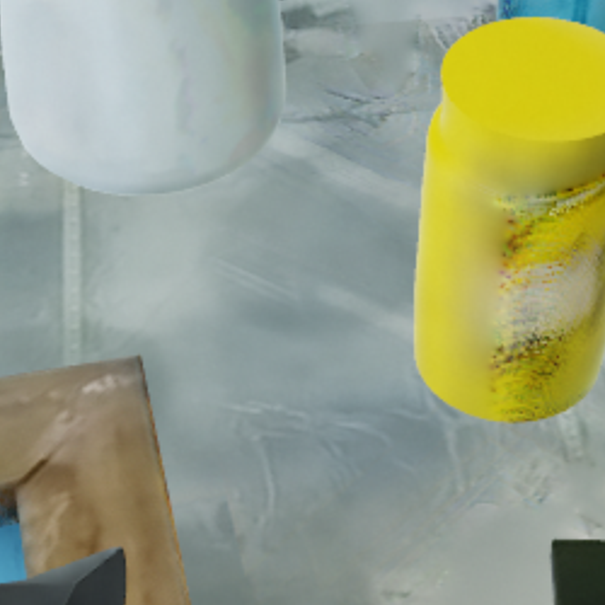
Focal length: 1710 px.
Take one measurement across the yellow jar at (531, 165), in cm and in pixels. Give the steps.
True span ≈ 11.8 cm
Edge pixels: (507, 422), (546, 17)
Apparent span = √((546 − 507)² + (422 − 17)²) = 407 px
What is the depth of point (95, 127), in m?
0.539
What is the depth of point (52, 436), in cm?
46.5
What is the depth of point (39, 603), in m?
0.185
